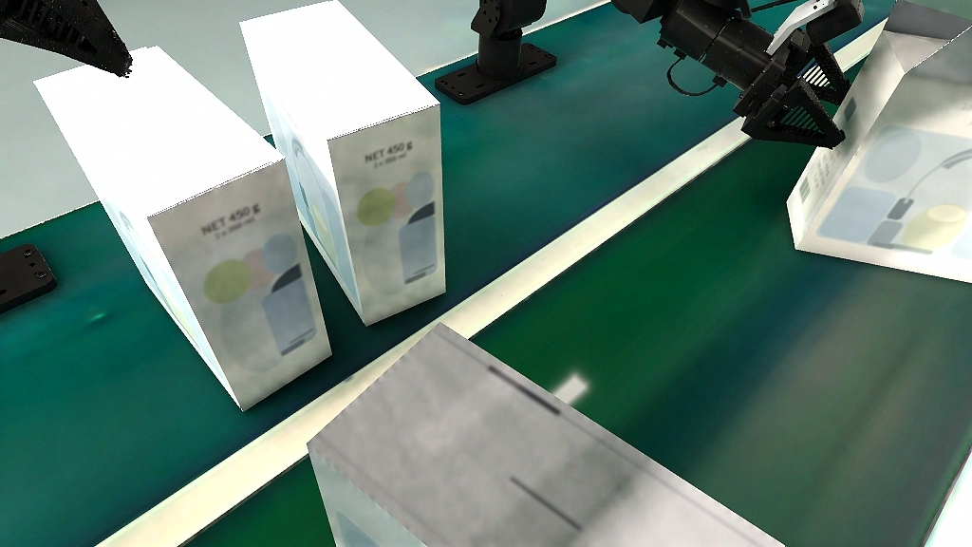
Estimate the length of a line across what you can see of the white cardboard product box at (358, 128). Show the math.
True size ≈ 27.9 cm
Edge pixels: (322, 3), (411, 306)
Size in the image = √((411 - 322)² + (306 - 3)²) = 316 px
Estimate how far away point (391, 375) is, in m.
0.271
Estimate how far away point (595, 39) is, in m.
0.992
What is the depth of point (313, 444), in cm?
24.5
